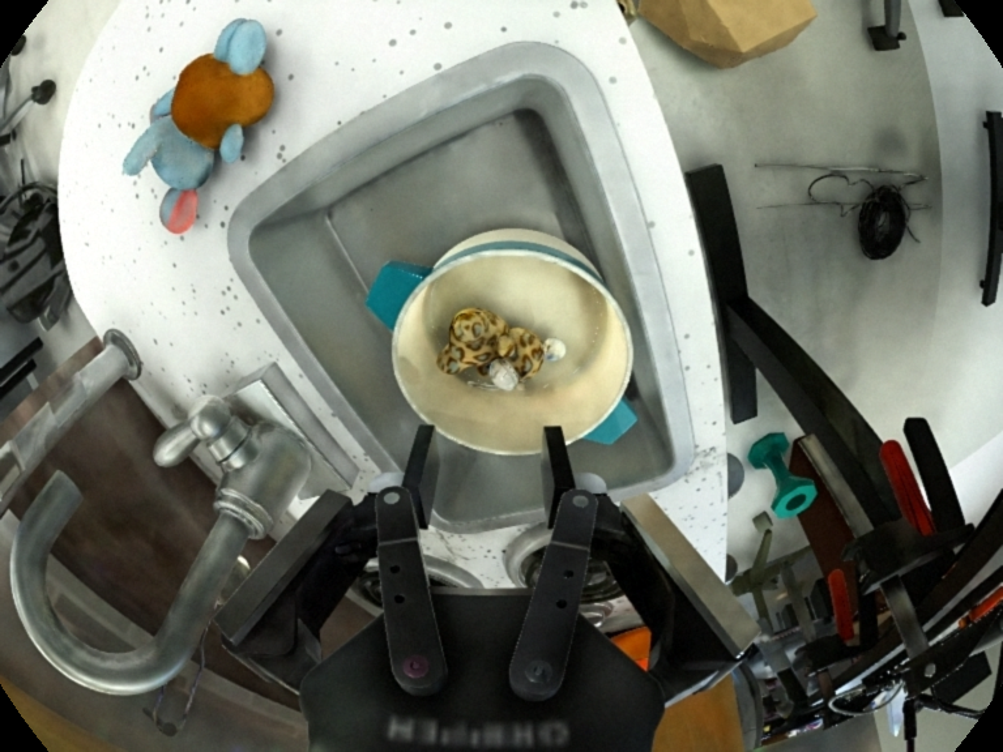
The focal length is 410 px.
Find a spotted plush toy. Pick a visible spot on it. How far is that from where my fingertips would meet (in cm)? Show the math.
Where the fingertips would meet: pixel (489, 444), depth ≈ 16.4 cm
Spotted plush toy: pixel (486, 344), depth ≈ 22.7 cm
Forward = object depth - fingertip depth = 22.7 - 16.4 = 6.3 cm
Right of the fingertips ≈ -0.4 cm
Down from the fingertips ≈ -4.6 cm
Distance = √(forward² + right² + down²) = √(6.3² + (-0.4)² + (-4.6)²) = 7.8 cm
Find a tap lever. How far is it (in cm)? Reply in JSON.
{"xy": [206, 411], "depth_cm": 16.8}
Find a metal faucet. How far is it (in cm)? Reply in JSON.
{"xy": [62, 505], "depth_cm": 9.2}
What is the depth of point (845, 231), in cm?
62.0
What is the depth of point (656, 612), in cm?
9.6
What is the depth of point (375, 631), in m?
0.081
